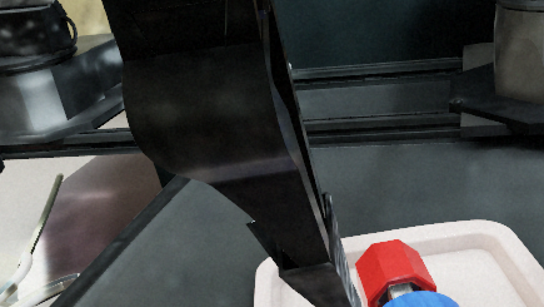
The distance between the lens and the point at (134, 261) is 40.3 cm.
From the look of it, the cap @ (399, 260) is 27.6 cm from the camera.
The segment joining the point at (240, 275) and the cap @ (399, 260) has a length of 11.9 cm.
The photo places the point at (352, 55) at a depth of 70.9 cm.
The estimated depth of the point at (240, 275) from the camera is 36.5 cm.
Seen from the camera, the point at (385, 68) lies further off than the point at (424, 114) by about 16.1 cm.
In camera coordinates, the point at (53, 57) has a depth of 62.0 cm.
Going straight from the point at (134, 261) to the point at (352, 55) covers 39.7 cm.
